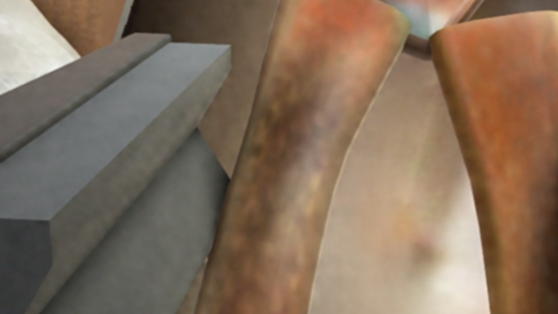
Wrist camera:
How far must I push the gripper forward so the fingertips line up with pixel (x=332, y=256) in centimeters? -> 10.6 cm
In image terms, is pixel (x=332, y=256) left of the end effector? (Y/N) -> Y
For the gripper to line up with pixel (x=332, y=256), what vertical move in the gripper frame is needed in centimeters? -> Down by 6.7 cm
